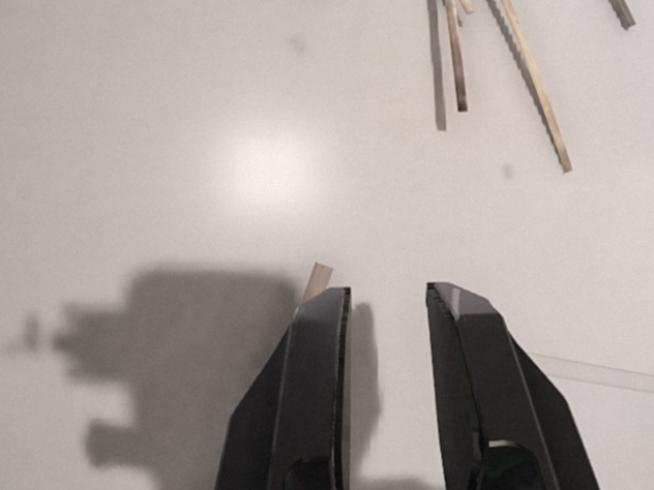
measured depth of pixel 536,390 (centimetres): 7
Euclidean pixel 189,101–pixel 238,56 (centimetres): 2
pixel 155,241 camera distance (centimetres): 15
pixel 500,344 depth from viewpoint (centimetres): 7
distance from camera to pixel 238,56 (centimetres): 16
